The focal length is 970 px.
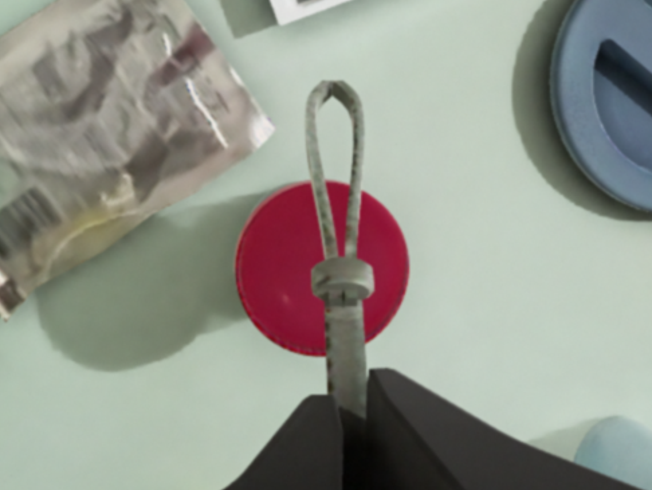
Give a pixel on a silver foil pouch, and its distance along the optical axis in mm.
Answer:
(24, 126), 299 mm

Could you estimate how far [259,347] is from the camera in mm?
324

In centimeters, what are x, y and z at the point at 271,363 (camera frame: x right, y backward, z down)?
(-1.8, -32.6, 4.0)

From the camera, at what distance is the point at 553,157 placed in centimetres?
32.8

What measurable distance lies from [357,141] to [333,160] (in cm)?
18.3

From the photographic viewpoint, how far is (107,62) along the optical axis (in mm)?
298

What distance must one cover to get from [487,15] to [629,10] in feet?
0.147

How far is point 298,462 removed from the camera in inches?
2.84

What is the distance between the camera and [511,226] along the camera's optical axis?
329 mm

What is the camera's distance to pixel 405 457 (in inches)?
2.84

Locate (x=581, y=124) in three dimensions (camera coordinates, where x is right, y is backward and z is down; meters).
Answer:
(0.083, -0.315, -0.039)

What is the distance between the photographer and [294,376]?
1.074 feet

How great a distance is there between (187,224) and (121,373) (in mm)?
54

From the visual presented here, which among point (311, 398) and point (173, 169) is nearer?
point (311, 398)

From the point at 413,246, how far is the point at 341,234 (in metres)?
0.069

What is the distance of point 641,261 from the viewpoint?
0.337 metres

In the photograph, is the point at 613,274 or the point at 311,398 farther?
the point at 613,274
